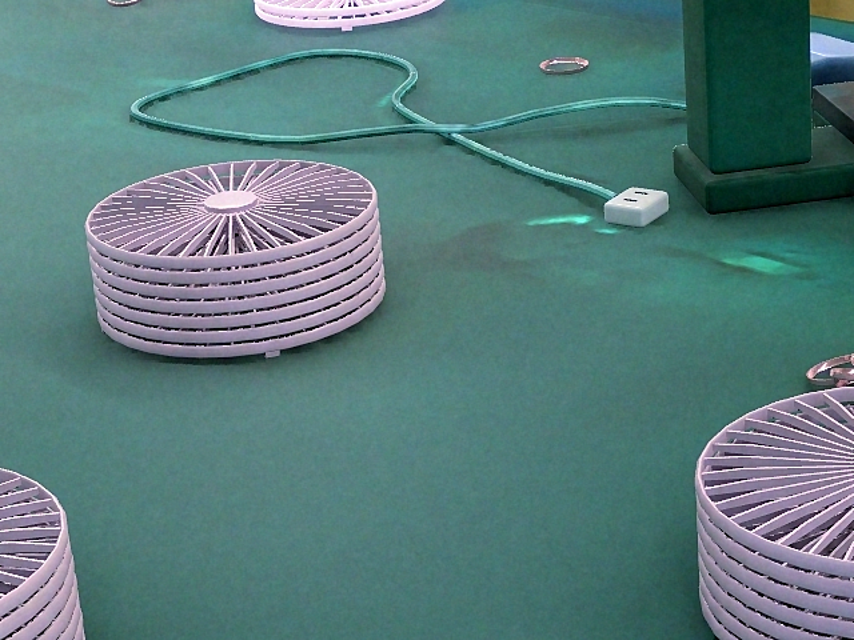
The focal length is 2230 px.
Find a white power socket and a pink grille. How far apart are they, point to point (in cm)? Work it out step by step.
White power socket: pixel (645, 203), depth ≈ 115.4 cm
Pink grille: pixel (175, 207), depth ≈ 107.8 cm
Difference in the image plane ≈ 23.5 cm
Depth difference = 115.4 − 107.8 = 7.6 cm
Distance = √(difference in the image plane² + depth difference²) = √(23.5² + 7.6²) = 24.7 cm
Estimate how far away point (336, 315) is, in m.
1.043
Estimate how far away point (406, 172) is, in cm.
127.0
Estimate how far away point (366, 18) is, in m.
1.571
